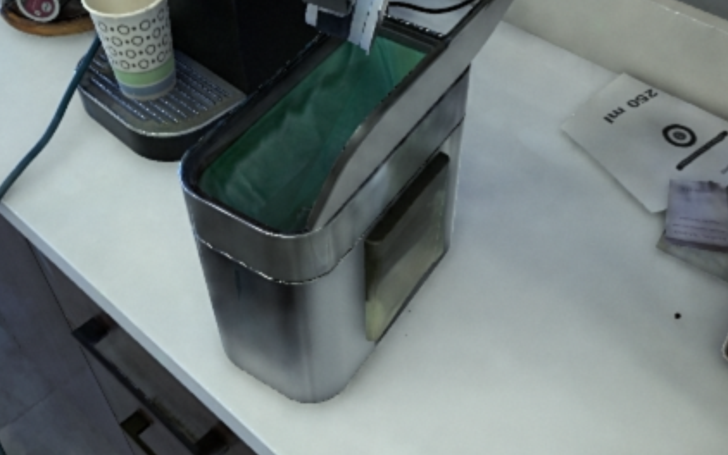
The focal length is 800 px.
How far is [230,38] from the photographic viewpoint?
32.14 inches

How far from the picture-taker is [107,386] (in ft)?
3.56

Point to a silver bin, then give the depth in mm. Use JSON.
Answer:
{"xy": [371, 197], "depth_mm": 545}

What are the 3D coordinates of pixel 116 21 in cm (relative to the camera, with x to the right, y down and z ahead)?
(-24.0, -20.0, 77.0)

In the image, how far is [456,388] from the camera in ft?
2.19

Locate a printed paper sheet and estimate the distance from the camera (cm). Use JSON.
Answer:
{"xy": [644, 123], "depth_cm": 86.7}

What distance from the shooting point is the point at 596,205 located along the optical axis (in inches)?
31.58

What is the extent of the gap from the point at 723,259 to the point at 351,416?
0.38 metres

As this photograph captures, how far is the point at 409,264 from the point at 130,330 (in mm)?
275

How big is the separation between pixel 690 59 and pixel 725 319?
11.93 inches

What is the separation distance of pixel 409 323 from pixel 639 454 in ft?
0.70

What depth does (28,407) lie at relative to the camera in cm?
161.2

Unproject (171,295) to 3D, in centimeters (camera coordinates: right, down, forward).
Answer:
(-17.7, 6.3, 73.3)

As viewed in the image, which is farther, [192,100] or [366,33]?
[192,100]

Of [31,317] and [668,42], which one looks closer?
[668,42]

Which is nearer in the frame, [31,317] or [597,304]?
[597,304]

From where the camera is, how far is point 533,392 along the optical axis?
2.183 feet

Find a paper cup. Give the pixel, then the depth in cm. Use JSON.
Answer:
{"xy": [112, 7], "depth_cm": 83.3}

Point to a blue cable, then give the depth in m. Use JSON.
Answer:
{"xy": [92, 52], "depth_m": 0.881}

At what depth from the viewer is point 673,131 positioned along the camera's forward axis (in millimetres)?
857

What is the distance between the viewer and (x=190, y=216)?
1.799ft
